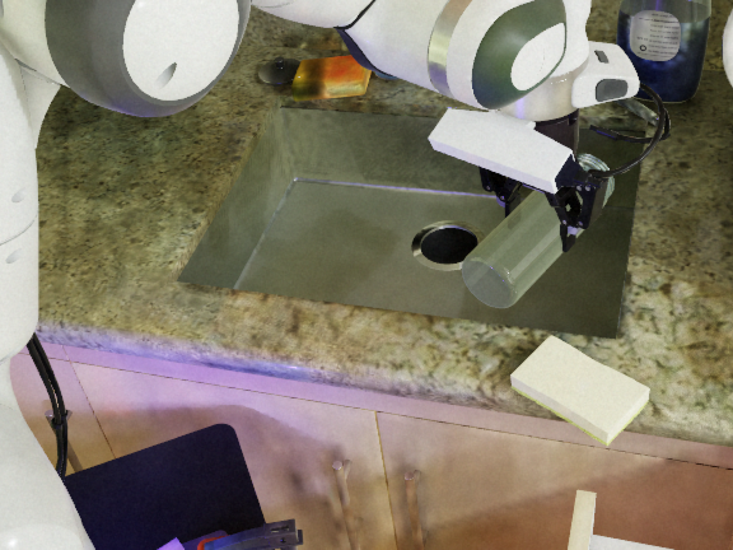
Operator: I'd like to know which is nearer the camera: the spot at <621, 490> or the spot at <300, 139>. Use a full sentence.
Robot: From the camera's viewpoint, the closer of the spot at <621, 490> and the spot at <300, 139> is the spot at <621, 490>.
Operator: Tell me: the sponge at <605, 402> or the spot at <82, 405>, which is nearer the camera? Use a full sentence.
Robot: For the sponge at <605, 402> versus the spot at <82, 405>, closer to the camera is the sponge at <605, 402>.
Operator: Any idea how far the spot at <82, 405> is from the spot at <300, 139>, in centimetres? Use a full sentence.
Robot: Measured point to point, the spot at <82, 405> and the spot at <300, 139> are 49.8 cm apart.
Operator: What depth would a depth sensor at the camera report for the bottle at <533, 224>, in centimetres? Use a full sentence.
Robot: From the lens, the bottle at <533, 224> is about 101.1 cm away.
